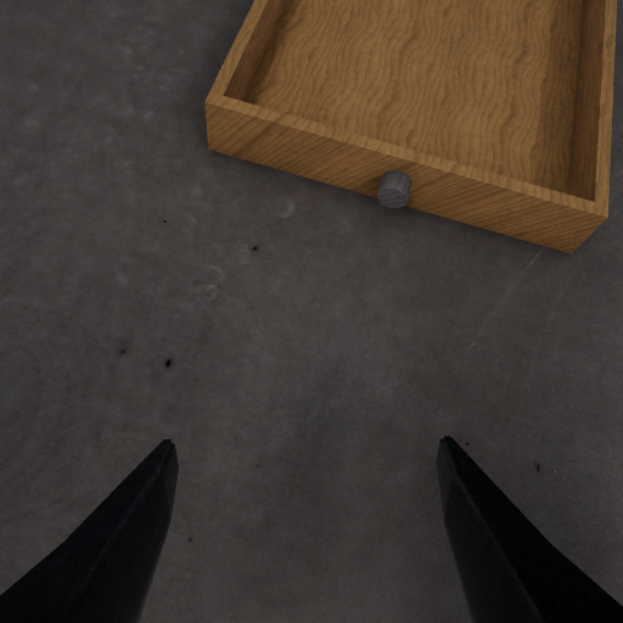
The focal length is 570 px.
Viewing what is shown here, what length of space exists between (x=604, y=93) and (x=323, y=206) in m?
0.189

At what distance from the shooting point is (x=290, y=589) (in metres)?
0.254

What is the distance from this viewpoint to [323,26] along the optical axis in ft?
1.330

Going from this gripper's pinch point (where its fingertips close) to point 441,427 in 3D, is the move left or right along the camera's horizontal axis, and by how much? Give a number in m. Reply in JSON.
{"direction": "right", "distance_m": 0.067}

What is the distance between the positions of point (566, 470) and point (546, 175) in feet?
0.610

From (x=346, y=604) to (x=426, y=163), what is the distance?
22.5 cm

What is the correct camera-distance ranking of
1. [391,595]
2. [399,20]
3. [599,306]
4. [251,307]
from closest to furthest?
1. [391,595]
2. [251,307]
3. [599,306]
4. [399,20]

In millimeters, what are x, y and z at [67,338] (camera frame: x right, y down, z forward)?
(-124, 14, 292)

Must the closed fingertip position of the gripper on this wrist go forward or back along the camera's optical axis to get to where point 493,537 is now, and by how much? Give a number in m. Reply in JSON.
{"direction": "back", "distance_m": 0.035}

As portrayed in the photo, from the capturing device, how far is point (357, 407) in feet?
0.962

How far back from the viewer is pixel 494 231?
350mm

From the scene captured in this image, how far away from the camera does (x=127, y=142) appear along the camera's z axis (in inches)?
13.74

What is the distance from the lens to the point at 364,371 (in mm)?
302

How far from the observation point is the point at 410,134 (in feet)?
1.216

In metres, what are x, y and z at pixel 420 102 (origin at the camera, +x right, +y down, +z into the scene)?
(0.073, -0.140, 0.384)

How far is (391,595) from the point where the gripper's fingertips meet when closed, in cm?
15.1

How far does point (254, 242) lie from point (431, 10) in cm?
24.1

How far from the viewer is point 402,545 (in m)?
0.267

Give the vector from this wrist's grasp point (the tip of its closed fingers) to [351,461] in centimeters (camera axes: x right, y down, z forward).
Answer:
(2.0, 3.8, 13.8)

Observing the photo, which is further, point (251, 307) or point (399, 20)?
point (399, 20)

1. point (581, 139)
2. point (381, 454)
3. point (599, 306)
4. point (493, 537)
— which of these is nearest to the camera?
point (493, 537)

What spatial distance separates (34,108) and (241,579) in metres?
0.297

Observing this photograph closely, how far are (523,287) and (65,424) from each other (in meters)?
0.259

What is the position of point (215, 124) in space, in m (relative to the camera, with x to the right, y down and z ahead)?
(-0.055, -0.108, 0.331)

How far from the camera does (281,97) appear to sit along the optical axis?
372 millimetres

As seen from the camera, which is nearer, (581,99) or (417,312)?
(417,312)

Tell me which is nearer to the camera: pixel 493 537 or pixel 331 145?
pixel 493 537
